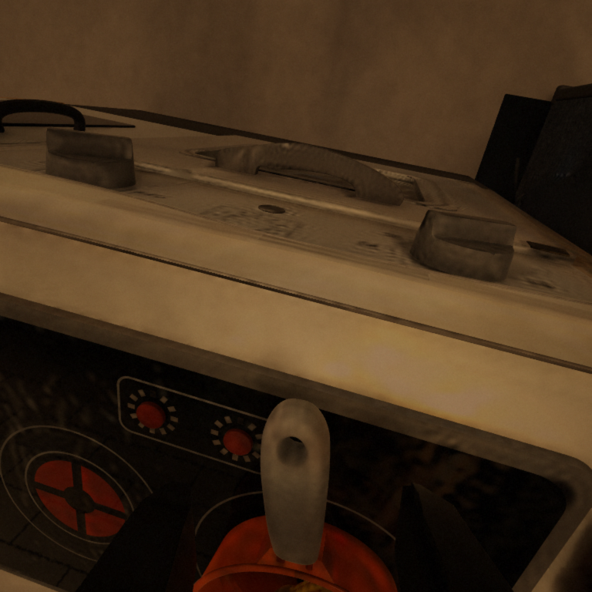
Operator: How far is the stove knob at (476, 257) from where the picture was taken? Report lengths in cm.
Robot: 15.4 cm.
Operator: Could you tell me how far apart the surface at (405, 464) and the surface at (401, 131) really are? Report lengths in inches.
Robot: 27.3 in.
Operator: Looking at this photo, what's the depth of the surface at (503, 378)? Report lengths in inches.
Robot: 4.9 in.
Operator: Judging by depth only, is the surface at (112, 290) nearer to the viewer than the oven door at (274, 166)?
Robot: Yes.
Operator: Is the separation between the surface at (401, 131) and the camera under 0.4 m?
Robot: No.
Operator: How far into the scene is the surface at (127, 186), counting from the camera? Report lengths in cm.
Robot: 19.6 cm.
